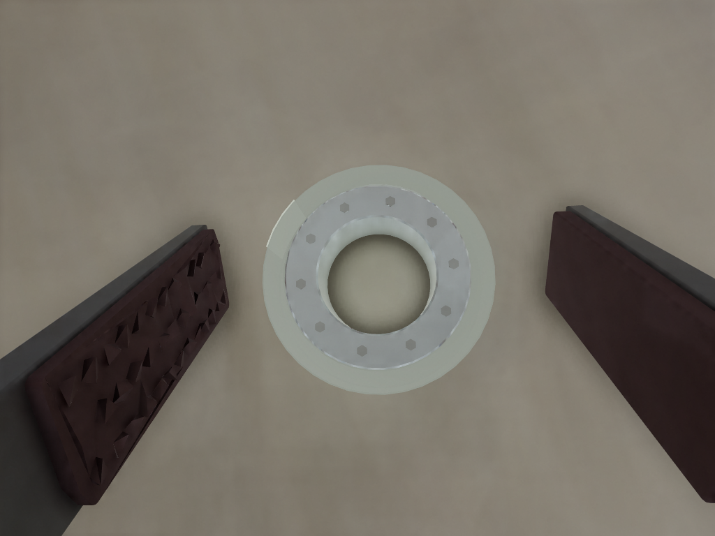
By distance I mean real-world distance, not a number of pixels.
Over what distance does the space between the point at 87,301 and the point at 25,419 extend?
0.020m

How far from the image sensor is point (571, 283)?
0.276 ft

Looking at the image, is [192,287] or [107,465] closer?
[107,465]

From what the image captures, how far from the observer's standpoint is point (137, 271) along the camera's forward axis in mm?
74

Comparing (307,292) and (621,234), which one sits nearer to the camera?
(621,234)

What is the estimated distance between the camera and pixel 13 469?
46mm

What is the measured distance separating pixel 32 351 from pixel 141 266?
0.084ft

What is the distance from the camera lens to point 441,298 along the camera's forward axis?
9.2 cm

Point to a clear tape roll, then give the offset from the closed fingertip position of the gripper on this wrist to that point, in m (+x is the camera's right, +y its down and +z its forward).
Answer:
[348,202], offset (-0.008, -0.013, -0.001)

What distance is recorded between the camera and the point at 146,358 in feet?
0.221

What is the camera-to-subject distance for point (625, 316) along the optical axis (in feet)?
0.213

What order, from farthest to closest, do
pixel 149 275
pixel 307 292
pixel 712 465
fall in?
1. pixel 307 292
2. pixel 149 275
3. pixel 712 465

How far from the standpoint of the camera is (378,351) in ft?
0.299

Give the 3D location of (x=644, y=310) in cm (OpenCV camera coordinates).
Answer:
(3.9, 0.6, 6.0)

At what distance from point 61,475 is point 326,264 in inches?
2.53

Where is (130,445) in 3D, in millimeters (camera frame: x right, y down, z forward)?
(-32, 25, 63)

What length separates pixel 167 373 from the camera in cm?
7.3

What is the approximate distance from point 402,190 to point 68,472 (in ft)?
0.247
